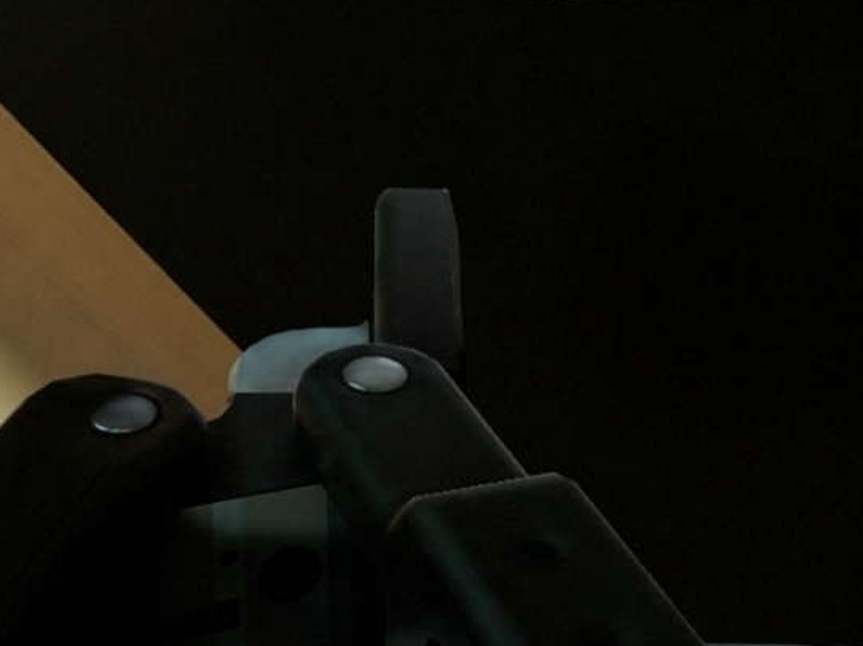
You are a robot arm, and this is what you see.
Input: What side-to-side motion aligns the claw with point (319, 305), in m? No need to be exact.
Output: 0.04m left
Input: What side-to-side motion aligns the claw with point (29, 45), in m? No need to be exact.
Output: 0.08m left
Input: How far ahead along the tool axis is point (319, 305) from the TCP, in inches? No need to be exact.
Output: 3in
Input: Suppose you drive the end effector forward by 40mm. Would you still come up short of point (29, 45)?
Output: yep
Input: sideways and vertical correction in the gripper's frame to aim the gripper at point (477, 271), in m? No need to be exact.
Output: 0.01m left; 0.04m down
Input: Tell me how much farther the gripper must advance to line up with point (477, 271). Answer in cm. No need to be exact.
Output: 7cm
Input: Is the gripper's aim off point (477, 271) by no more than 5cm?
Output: yep
